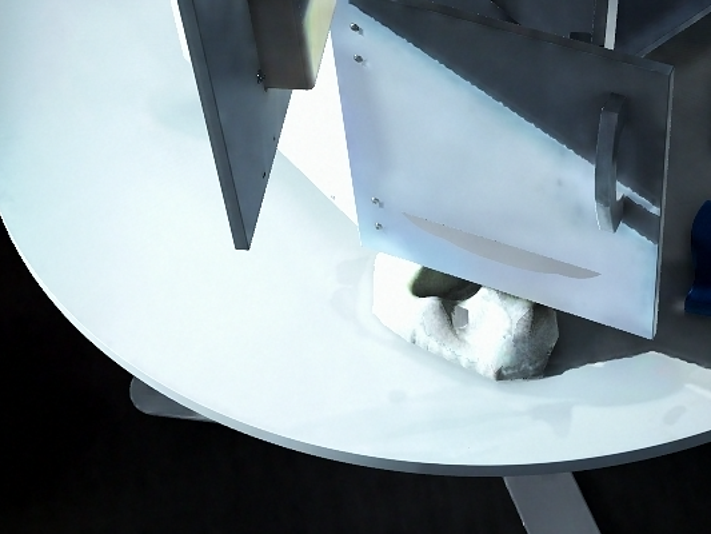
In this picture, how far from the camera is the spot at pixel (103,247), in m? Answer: 1.57 metres.
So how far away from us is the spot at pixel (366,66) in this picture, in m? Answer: 1.28 metres.
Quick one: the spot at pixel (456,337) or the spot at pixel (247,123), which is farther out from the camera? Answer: The spot at pixel (456,337).
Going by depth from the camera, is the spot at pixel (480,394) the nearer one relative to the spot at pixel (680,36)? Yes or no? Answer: Yes.
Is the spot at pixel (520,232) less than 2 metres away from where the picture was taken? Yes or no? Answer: Yes.
